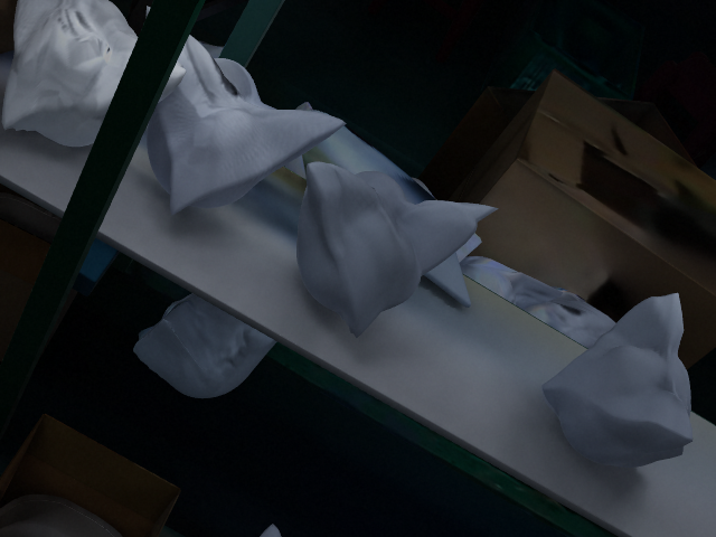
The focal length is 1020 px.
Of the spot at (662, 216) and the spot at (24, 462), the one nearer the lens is the spot at (24, 462).
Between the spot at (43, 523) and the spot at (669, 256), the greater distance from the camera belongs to the spot at (669, 256).
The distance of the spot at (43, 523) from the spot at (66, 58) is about 0.56 metres.
